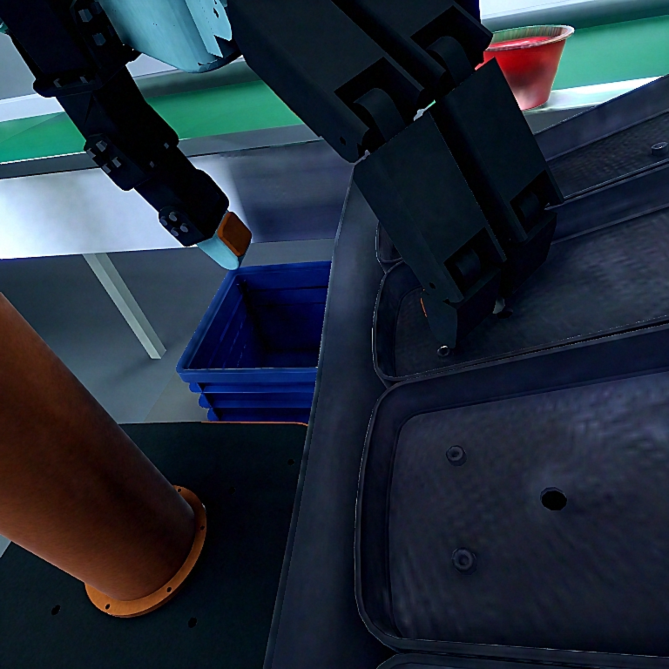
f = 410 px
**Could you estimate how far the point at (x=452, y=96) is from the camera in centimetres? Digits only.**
10.4

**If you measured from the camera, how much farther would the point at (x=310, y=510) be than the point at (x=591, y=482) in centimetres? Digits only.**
2.9

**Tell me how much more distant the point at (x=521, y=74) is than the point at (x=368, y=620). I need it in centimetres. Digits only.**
20.1

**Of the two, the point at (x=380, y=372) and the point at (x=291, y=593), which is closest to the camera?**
point at (x=291, y=593)

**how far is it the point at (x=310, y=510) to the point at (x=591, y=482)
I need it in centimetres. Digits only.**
8.2

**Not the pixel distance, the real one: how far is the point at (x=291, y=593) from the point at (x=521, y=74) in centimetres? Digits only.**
34.8

